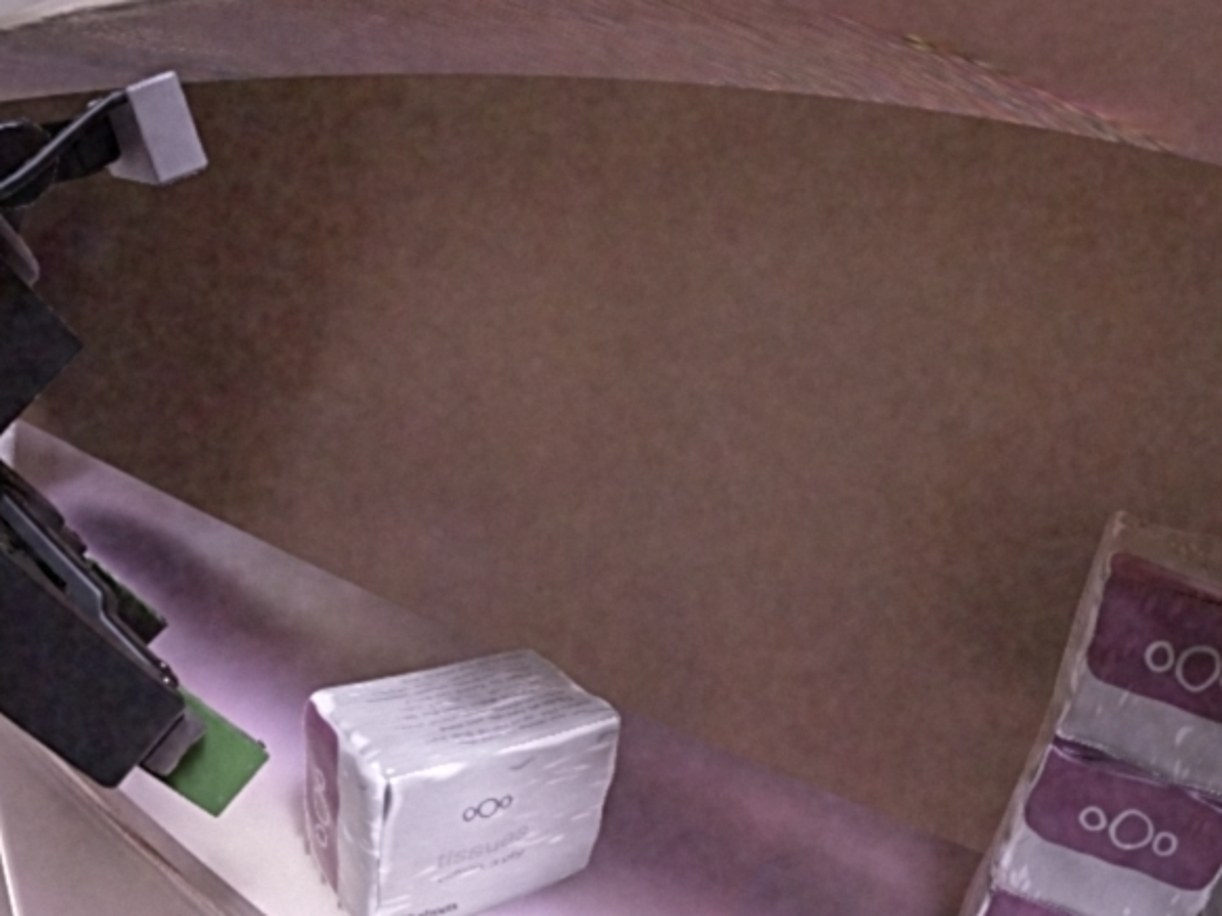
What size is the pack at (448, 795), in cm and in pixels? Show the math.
Actual size ~ 11.4 cm
Edges: (308, 824), (613, 763)
Apparent size = sqrt((613 - 308)**2 + (824 - 763)**2) = 311 px
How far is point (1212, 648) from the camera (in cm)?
22.6
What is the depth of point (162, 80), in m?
0.184
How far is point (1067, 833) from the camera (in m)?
0.261
